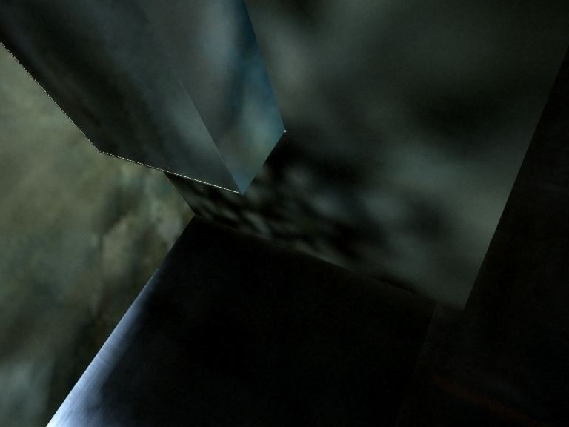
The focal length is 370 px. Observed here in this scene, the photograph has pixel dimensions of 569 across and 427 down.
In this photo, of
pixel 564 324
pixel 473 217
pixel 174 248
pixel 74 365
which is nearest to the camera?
pixel 473 217

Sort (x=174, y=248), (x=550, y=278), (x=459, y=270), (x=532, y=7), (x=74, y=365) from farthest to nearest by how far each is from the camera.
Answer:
(x=174, y=248), (x=74, y=365), (x=550, y=278), (x=459, y=270), (x=532, y=7)

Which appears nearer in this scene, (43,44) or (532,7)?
(532,7)

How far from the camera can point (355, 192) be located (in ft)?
4.10

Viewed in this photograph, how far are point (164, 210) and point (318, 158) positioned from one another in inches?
44.89

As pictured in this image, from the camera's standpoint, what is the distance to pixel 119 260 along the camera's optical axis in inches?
71.75

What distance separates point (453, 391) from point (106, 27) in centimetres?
160.5

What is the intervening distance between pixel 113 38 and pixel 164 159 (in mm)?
429

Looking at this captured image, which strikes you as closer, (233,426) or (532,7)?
(532,7)

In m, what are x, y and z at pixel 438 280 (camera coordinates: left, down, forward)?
(-0.591, 0.258, 1.476)

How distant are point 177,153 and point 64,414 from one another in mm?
1538

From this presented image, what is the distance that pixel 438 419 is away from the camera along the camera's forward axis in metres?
1.40

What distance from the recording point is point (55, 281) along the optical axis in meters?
1.54

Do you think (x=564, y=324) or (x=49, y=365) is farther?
(x=49, y=365)

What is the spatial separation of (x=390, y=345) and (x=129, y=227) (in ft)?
4.40

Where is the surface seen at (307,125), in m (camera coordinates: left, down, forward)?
(-0.063, -0.257, 1.086)

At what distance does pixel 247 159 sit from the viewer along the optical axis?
1020 mm

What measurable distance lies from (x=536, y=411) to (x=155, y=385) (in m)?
1.52

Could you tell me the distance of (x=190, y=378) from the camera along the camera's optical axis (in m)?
1.68

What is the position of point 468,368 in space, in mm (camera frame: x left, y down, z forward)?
(-697, 592, 1469)

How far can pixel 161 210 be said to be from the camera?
78.16 inches

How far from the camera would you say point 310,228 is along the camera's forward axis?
1638 millimetres

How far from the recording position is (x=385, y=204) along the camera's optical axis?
1229 mm
